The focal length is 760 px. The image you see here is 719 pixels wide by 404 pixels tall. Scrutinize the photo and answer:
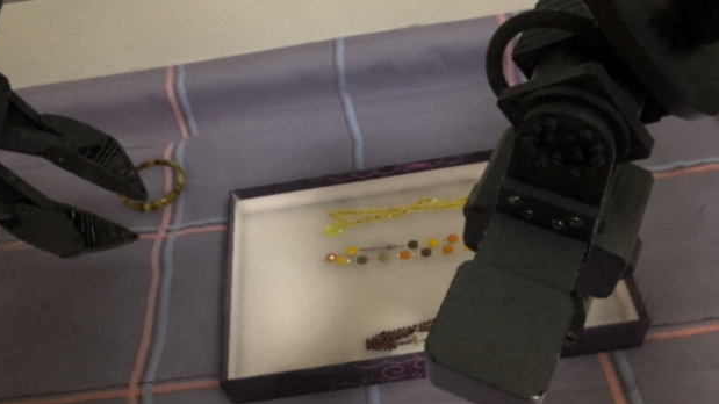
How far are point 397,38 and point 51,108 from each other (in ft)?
1.196

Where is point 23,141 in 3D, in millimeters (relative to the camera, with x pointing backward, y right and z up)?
(-477, -212, 38)

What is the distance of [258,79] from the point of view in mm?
770

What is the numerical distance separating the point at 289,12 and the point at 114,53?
0.621 feet

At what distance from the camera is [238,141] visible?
2.482 feet

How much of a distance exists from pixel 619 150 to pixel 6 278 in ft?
1.909

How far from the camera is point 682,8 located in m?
0.259

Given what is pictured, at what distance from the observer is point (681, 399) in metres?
0.523

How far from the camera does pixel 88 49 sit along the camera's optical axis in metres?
0.777

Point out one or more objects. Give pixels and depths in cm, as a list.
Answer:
- dark red bead necklace [374, 339]: 57.7 cm
- yellow bead necklace [330, 231]: 65.4 cm
- mixed colour bead necklace [337, 255]: 63.6 cm
- brown mottled bangle [132, 204]: 70.6 cm

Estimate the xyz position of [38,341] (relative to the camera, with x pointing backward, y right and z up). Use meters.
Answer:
(-0.629, -0.267, -0.116)

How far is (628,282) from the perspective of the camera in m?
0.561

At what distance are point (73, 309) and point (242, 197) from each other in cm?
17.2

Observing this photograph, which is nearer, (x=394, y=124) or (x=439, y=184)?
(x=439, y=184)

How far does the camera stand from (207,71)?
0.775 m

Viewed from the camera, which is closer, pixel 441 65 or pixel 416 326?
pixel 416 326

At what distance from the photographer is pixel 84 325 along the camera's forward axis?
634 millimetres

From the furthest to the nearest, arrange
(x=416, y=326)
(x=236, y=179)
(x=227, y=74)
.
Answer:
1. (x=227, y=74)
2. (x=236, y=179)
3. (x=416, y=326)
